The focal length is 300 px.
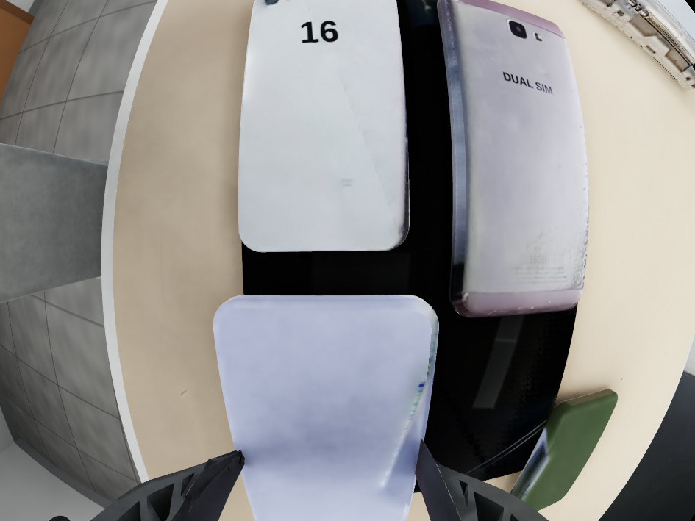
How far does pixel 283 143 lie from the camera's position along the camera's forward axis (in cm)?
9.5

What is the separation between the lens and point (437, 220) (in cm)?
10.8

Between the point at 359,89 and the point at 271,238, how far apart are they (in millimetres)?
61

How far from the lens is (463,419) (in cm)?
11.8

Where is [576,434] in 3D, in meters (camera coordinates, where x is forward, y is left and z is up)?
(0.116, -0.133, -0.099)

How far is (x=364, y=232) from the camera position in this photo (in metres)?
0.10

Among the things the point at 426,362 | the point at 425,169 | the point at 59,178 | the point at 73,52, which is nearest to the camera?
the point at 426,362

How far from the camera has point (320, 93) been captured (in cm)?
9.4

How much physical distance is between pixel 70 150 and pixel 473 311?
1.43 metres

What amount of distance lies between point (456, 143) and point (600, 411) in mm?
173

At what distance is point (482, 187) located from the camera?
0.320 feet

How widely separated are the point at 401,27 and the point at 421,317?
4.53 inches

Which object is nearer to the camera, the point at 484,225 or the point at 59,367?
the point at 484,225

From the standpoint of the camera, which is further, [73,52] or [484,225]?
[73,52]

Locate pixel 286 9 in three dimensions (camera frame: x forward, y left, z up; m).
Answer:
(0.089, 0.023, 0.100)

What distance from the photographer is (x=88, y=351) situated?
880mm

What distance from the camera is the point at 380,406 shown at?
0.271 feet
